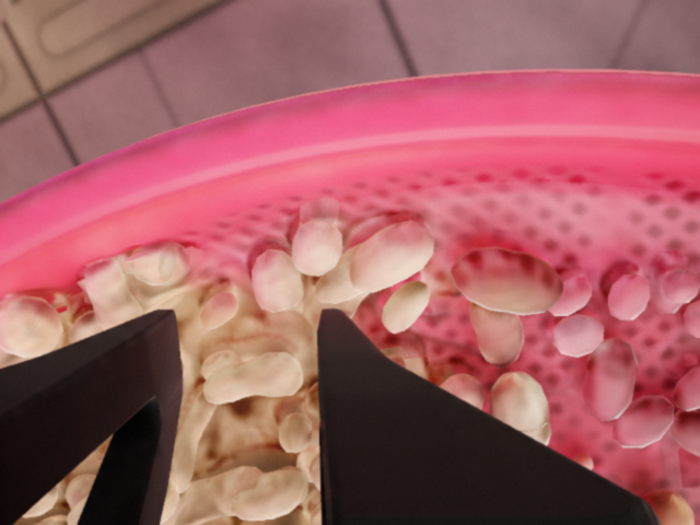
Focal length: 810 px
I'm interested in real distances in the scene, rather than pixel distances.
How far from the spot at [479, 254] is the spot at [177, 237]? 77 millimeters
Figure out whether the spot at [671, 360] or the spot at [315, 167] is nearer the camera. The spot at [315, 167]
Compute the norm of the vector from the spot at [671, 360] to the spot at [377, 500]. 182 millimeters
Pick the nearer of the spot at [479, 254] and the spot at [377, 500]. The spot at [377, 500]
